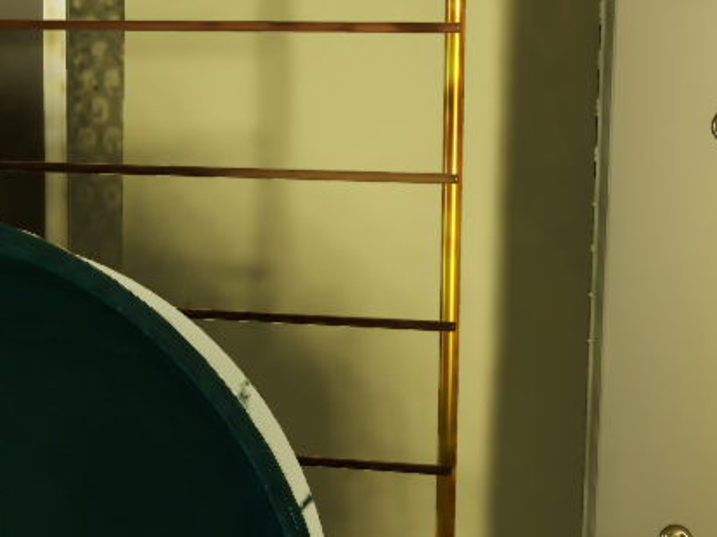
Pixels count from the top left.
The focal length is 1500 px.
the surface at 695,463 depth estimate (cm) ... 34
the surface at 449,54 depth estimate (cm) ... 27
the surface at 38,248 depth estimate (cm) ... 18
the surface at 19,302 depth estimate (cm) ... 22
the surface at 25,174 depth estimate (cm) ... 36
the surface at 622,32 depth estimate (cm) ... 33
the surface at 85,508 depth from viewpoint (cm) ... 22
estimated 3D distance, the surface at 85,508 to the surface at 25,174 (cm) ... 15
